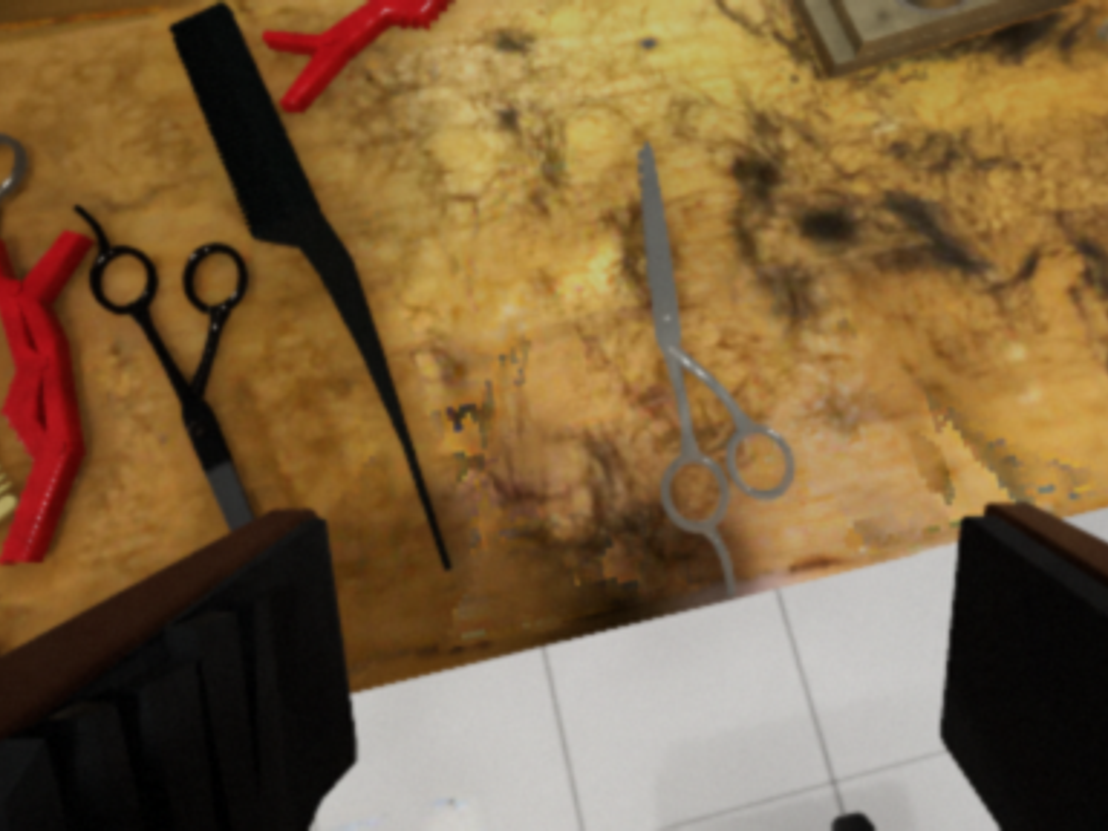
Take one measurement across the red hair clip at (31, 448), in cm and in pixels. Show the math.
Real size ≈ 10.0 cm
Opposite edges: (31, 269), (31, 562)
Apparent size = 562 - 269 = 293 px
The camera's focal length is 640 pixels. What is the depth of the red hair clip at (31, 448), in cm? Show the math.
Depth = focal length · real size / apparent size = 640 · 10.0 / 293 = 21.8 cm
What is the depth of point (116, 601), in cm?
4.5
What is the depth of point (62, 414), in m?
0.211
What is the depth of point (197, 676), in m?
0.042
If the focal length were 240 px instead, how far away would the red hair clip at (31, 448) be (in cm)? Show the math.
Depth = focal length · real size / apparent size = 240 · 10.0 / 293 = 8.2 cm
